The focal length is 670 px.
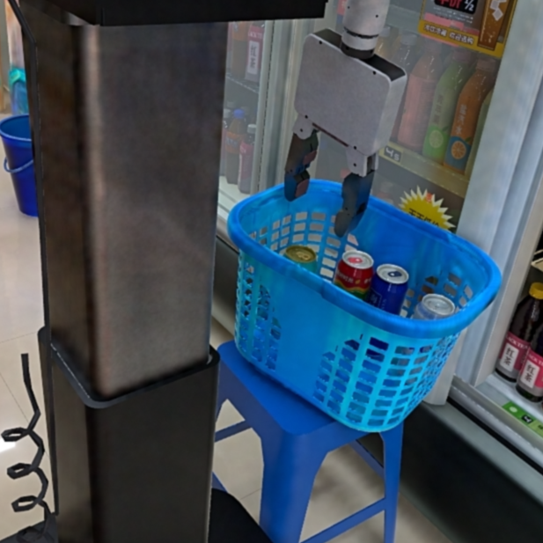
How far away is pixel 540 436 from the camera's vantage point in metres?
1.162

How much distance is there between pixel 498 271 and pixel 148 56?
2.418 feet

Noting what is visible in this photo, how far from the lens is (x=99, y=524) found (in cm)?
68.3

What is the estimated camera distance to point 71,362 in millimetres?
637

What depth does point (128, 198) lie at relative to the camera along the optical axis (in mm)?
523

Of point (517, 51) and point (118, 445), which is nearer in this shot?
point (118, 445)

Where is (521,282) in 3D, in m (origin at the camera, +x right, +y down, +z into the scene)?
(0.440, 0.019, 1.173)

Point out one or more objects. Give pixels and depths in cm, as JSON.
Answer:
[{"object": "blue shopping basket", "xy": [336, 319], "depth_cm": 97.9}]

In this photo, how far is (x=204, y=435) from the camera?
2.325ft

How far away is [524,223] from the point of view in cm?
108.6

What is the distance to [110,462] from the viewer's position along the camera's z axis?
64.1cm

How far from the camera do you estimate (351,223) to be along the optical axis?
1.050m

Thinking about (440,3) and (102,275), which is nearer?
(102,275)

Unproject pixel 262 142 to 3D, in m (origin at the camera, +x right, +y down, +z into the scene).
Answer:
(-0.019, -0.287, 1.485)

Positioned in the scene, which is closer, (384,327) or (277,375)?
(384,327)

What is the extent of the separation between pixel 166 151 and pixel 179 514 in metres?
0.427

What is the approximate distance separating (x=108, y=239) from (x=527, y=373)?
0.920 m

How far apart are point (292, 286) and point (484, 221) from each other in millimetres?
345
